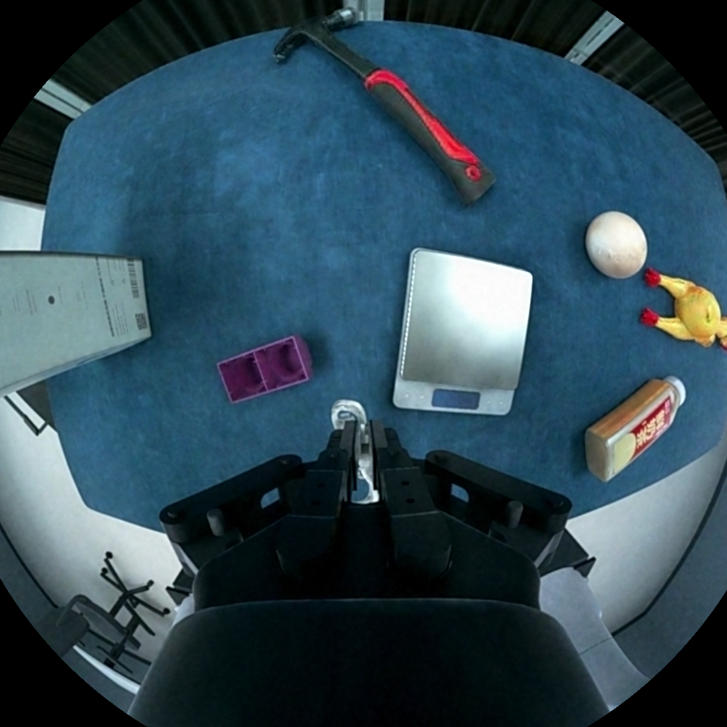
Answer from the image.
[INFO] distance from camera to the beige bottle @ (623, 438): 20.4 centimetres
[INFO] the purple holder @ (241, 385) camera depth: 21.3 centimetres
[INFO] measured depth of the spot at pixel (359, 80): 18.4 centimetres
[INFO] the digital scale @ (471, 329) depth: 20.9 centimetres
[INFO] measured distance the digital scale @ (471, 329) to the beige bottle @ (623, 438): 20.3 centimetres
